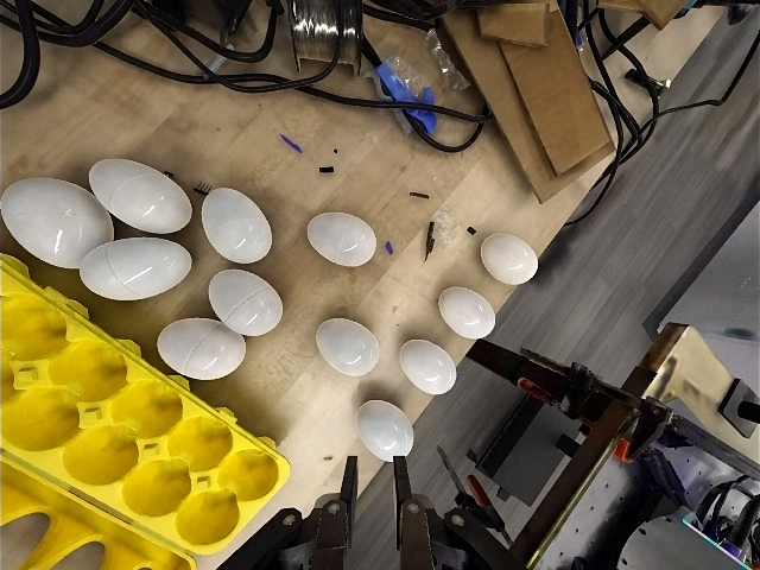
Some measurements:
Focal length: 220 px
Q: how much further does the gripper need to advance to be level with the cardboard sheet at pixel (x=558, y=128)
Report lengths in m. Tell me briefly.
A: Looks like 0.049 metres.
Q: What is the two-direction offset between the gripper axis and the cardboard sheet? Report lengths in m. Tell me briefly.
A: It needs 0.189 metres to the right and 0.294 metres up.
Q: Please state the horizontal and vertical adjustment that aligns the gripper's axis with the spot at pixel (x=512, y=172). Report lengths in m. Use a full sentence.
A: Move 0.159 metres to the right and 0.267 metres up to align with the spot at pixel (x=512, y=172).
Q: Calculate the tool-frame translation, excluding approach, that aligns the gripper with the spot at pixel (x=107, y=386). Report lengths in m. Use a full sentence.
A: The gripper should go 0.210 metres to the left and 0.047 metres up.
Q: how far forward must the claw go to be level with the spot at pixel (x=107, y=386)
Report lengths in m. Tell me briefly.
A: 0.021 metres ahead.
